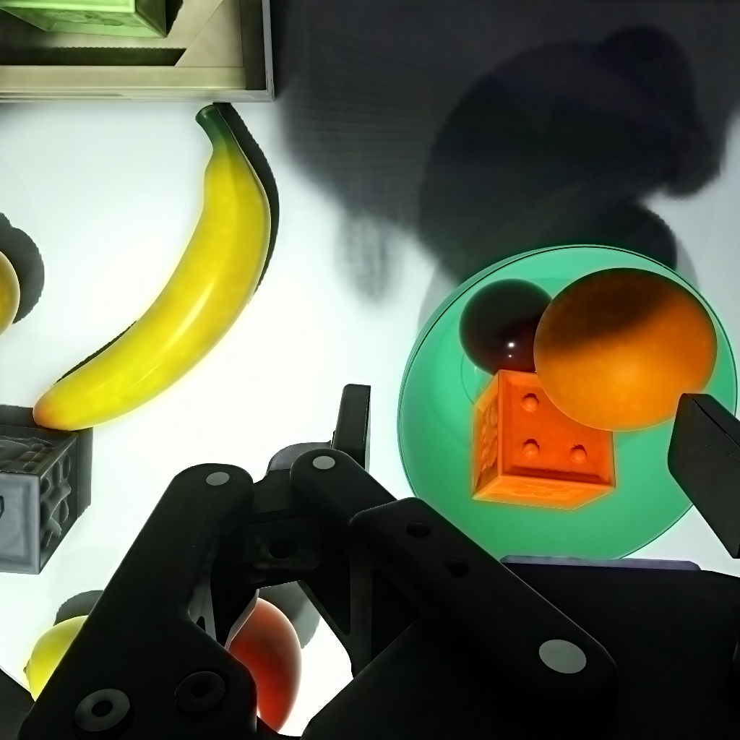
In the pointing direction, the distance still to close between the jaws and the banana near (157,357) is 0.132 m.
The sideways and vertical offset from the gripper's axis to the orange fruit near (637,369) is 0.059 m to the right and 0.017 m down.
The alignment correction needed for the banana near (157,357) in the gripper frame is 0.144 m to the left and 0.037 m down.
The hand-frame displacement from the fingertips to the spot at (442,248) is 0.006 m to the left, 0.005 m up and 0.187 m forward.
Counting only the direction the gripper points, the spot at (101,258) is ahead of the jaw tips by 0.168 m.
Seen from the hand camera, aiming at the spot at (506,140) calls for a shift up.
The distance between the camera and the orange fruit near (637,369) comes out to 0.244 m.
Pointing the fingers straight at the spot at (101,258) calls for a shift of 0.180 m to the left and 0.003 m up.
